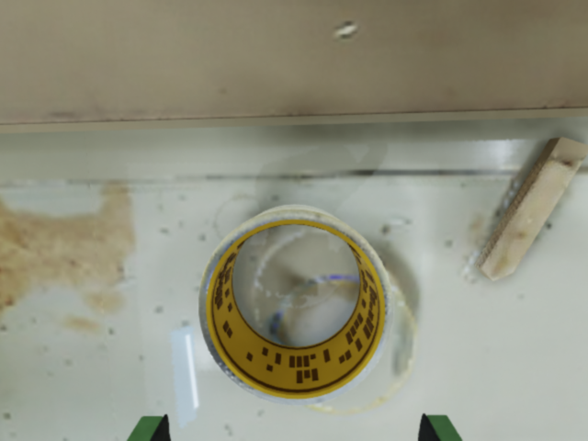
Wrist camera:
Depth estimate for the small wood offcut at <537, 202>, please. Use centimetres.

approximately 14.6 centimetres

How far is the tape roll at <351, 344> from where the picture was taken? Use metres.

approximately 0.140 metres

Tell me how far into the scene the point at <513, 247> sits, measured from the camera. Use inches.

approximately 5.9 inches

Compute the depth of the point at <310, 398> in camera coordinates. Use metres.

approximately 0.125 metres

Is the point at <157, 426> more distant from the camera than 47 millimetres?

yep

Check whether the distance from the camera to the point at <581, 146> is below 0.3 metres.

yep

